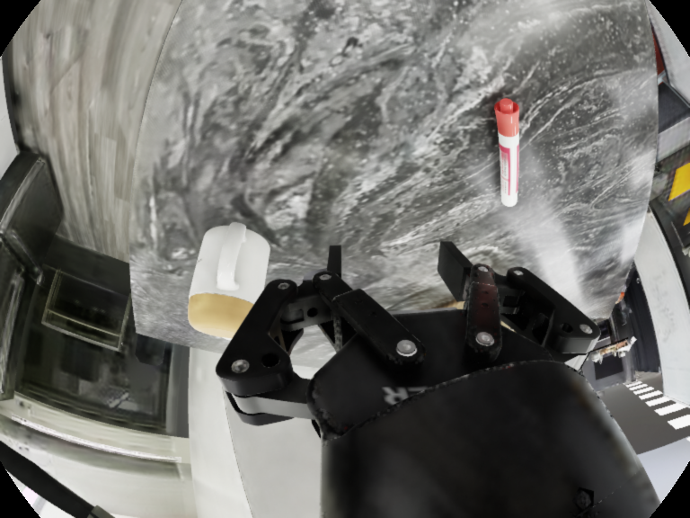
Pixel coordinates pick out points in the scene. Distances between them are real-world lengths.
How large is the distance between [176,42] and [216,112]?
64 millimetres

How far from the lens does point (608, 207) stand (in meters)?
0.243

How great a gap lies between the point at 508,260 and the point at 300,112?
0.363 m

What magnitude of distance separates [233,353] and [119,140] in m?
1.816

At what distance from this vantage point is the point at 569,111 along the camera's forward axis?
14.8cm

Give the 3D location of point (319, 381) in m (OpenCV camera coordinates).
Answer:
(-0.007, 0.035, 0.072)

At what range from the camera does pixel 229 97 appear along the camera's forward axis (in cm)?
15.9

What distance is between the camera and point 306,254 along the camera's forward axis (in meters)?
0.359

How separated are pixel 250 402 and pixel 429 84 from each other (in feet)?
0.652

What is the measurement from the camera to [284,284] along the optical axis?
0.381 feet

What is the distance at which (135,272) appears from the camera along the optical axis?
1.352 ft

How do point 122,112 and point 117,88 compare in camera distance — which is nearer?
point 117,88

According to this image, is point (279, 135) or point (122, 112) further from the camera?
point (122, 112)

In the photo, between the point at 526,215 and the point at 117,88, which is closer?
the point at 526,215

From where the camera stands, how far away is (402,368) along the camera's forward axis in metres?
0.071

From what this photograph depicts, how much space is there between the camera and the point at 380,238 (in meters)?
0.325

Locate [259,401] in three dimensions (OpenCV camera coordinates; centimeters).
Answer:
(-2.6, 4.4, 7.4)
